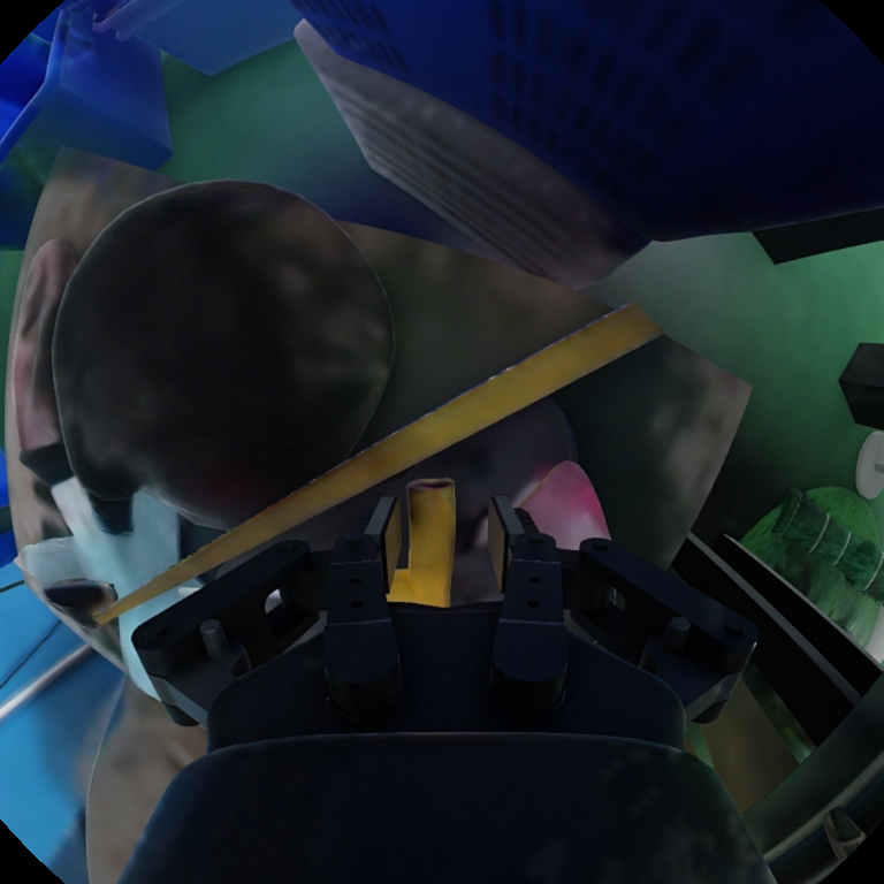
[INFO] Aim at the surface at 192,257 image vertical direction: up
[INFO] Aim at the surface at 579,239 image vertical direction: up
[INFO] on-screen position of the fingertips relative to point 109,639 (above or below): above
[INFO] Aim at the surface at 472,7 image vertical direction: up
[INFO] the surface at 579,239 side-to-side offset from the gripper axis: right: 4.9 inches
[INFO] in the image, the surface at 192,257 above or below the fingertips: above
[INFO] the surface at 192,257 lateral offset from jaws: left: 4.3 inches
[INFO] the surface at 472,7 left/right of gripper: right
